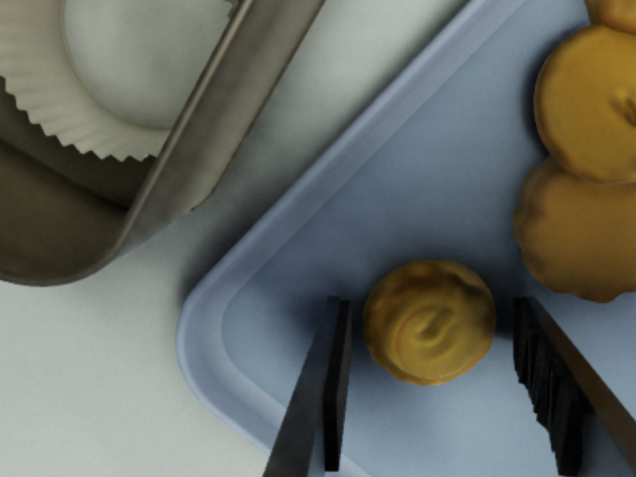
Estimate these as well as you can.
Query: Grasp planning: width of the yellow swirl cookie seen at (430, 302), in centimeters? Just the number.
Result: 4.0
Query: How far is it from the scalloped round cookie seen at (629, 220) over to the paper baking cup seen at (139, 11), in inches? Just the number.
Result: 5.7
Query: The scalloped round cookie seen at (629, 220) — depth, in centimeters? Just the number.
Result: 13.2
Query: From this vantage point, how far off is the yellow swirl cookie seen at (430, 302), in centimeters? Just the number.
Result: 13.9
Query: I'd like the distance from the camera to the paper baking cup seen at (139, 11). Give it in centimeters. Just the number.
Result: 13.1
